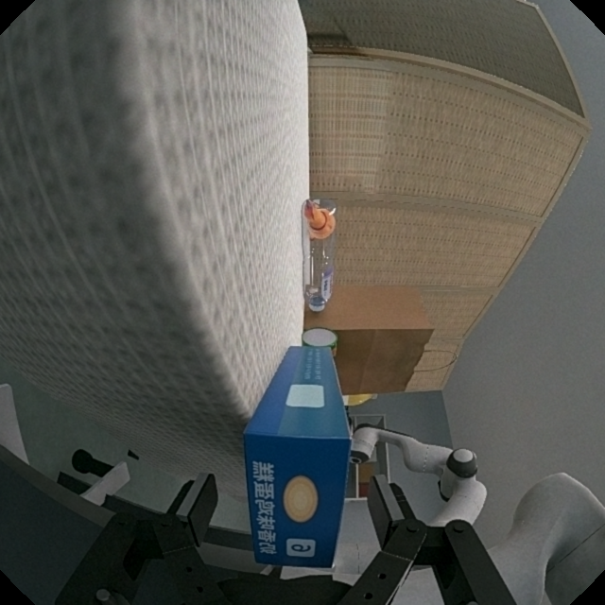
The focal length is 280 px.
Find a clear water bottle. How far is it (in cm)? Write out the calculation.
Pixel: (315, 294)
Edge pixels: (302, 251), (333, 251)
Apparent size = 333 − 302 = 31 px
True size ≈ 5.2 cm
Depth = focal length × true size ÷ apparent size = 280 × 5.2 ÷ 31 = 47.0 cm
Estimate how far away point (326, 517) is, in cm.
10.0
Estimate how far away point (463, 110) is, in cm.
56.2
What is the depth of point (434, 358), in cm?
165.8
